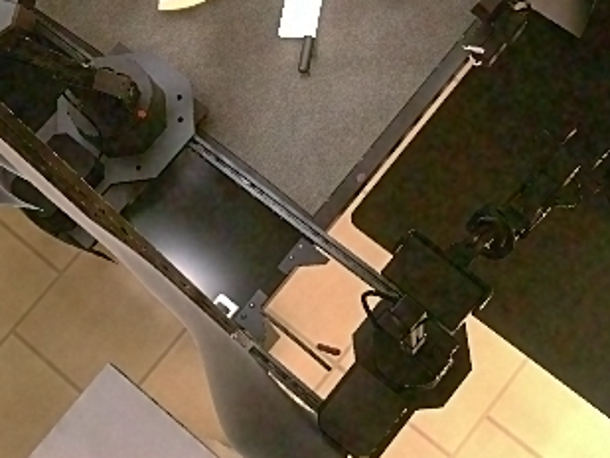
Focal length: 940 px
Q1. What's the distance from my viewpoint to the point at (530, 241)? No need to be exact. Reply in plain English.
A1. I'd estimate 2.1 meters.

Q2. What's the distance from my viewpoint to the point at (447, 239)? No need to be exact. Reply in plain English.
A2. I'd estimate 2.1 meters.

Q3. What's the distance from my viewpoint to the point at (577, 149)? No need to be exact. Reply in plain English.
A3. I'd estimate 2.1 meters.

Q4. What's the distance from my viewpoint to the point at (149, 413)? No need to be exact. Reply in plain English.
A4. I'd estimate 1.3 meters.

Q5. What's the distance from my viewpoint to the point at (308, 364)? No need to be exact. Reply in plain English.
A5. I'd estimate 2.1 meters.

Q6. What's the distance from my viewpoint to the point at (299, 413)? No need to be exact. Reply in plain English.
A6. I'd estimate 1.3 meters.

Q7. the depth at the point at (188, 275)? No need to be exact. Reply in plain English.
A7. Looks like 1.4 meters.

